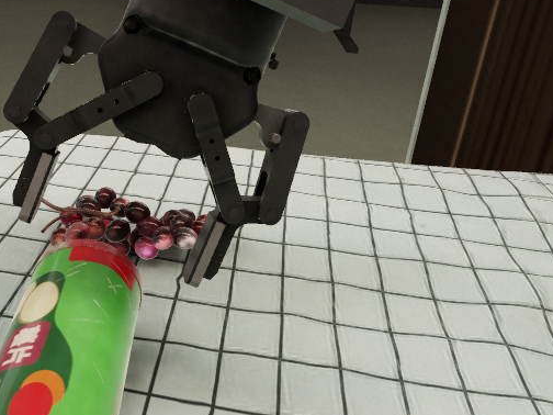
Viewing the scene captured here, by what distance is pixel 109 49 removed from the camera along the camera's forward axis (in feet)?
0.941

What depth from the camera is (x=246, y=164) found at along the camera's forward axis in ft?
2.165

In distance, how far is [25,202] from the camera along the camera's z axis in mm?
293

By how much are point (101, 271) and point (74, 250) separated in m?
0.024

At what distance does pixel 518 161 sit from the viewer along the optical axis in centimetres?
95.3

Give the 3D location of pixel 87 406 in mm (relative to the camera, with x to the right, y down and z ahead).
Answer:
(-81, 85, 261)

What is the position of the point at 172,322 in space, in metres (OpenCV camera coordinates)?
(-0.072, 0.078, 0.423)

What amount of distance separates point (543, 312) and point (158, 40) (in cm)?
35.5

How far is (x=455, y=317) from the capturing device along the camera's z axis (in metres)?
0.477

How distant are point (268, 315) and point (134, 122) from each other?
0.198m

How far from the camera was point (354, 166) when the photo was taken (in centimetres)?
68.9

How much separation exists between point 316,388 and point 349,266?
144 millimetres

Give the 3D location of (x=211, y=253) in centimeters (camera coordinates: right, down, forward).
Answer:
(-3.4, 2.3, 32.0)

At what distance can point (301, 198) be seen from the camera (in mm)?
607

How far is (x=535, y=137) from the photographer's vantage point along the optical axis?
35.38 inches

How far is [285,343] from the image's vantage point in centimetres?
42.0
